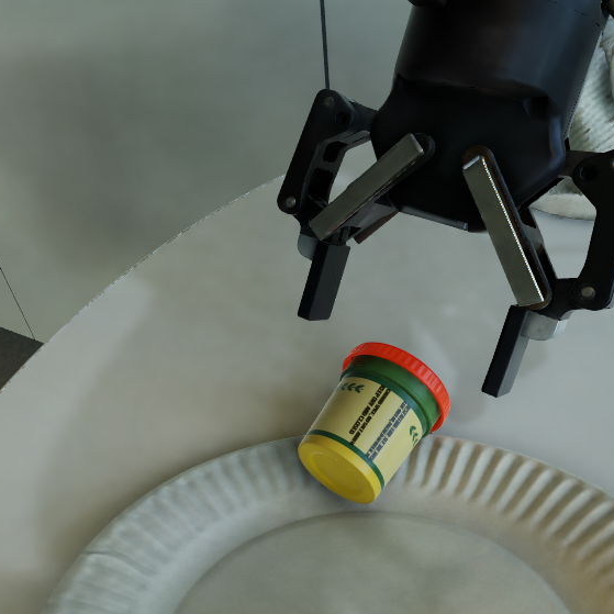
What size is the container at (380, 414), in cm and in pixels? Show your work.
True size ≈ 6.2 cm
Edge pixels: (323, 484), (409, 371)
Size in pixels = √((409 - 323)² + (484 - 371)²) = 142 px
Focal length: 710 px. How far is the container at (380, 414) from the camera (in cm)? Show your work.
Depth = focal length · true size / size in pixels = 710 · 6.2 / 142 = 31.0 cm
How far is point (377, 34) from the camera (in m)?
0.917
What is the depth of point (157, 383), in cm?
38.0
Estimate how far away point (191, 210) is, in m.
1.329
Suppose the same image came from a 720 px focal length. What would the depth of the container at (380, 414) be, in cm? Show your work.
Depth = focal length · true size / size in pixels = 720 · 6.2 / 142 = 31.4 cm
